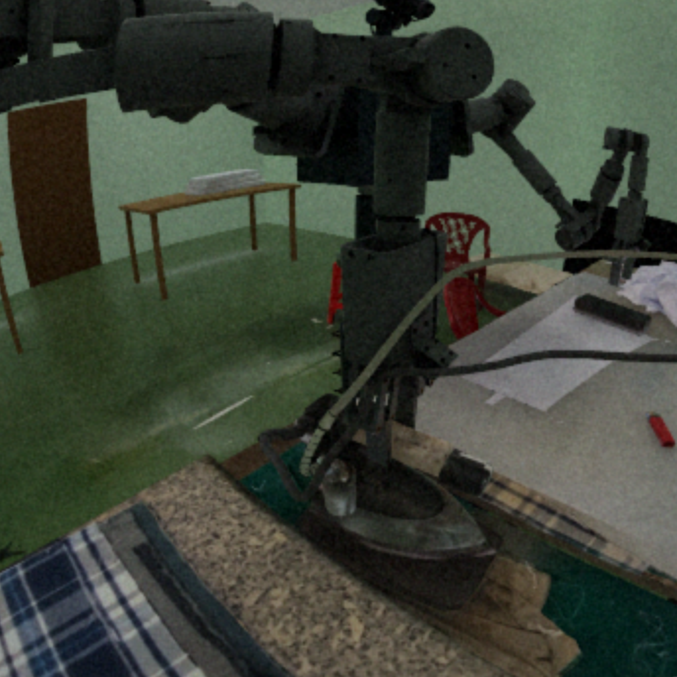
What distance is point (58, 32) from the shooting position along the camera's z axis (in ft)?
0.671

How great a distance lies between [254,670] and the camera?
0.298 meters

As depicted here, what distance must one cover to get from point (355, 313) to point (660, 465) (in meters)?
0.470

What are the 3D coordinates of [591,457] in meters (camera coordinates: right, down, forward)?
(0.326, 0.155, 0.501)

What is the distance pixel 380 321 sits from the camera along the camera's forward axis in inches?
12.71

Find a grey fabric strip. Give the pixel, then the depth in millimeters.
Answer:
(156, 589), 370 millimeters

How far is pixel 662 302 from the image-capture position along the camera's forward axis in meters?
0.929

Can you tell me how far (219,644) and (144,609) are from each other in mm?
87

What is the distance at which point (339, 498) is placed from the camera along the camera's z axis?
41.7 cm

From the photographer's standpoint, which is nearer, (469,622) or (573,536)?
(469,622)

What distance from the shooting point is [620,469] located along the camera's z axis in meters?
0.472

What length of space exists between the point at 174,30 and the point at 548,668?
0.533 metres

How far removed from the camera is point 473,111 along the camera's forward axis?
2.919ft

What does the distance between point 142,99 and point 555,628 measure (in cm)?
51.9

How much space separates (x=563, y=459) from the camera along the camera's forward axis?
50.4 centimetres

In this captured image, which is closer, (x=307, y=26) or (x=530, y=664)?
(x=307, y=26)

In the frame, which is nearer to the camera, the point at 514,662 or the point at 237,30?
the point at 237,30

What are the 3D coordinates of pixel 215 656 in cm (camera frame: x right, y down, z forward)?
(-11.8, 26.5, 30.8)
